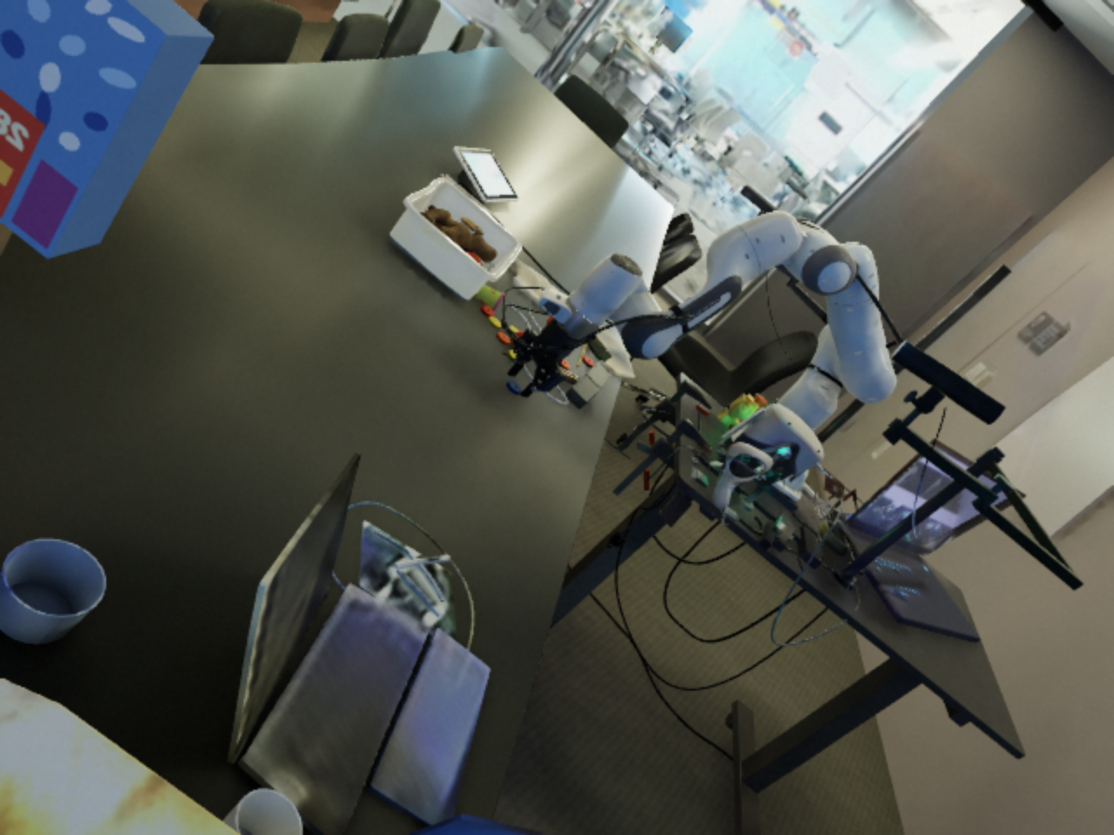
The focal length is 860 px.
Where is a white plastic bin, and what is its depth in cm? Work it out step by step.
Pixel: (413, 239)
Edge pixels: (405, 199), (499, 276)
Apparent size = sqrt((499 - 405)^2 + (276 - 199)^2) = 122 px
Real size ≈ 26.3 cm
Depth = focal length * real size / apparent size = 860 * 26.3 / 122 = 185.4 cm
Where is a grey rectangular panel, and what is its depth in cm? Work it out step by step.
Pixel: (305, 741)
Edge pixels: (287, 682), (383, 737)
Apparent size = sqrt((383 - 287)^2 + (737 - 682)^2) = 111 px
Real size ≈ 12.4 cm
Depth = focal length * real size / apparent size = 860 * 12.4 / 111 = 96.1 cm
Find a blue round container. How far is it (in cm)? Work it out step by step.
Pixel: (47, 592)
Edge pixels: (53, 539), (53, 641)
Apparent size = 641 - 539 = 102 px
Real size ≈ 9.4 cm
Depth = focal length * real size / apparent size = 860 * 9.4 / 102 = 79.3 cm
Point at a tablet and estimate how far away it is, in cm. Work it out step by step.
Pixel: (486, 181)
Edge pixels: (465, 148), (496, 201)
Apparent size = sqrt((496 - 465)^2 + (201 - 148)^2) = 61 px
Real size ≈ 18.3 cm
Depth = focal length * real size / apparent size = 860 * 18.3 / 61 = 258.0 cm
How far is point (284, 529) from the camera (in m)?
1.099
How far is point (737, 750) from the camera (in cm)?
258.4
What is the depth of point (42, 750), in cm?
53.0
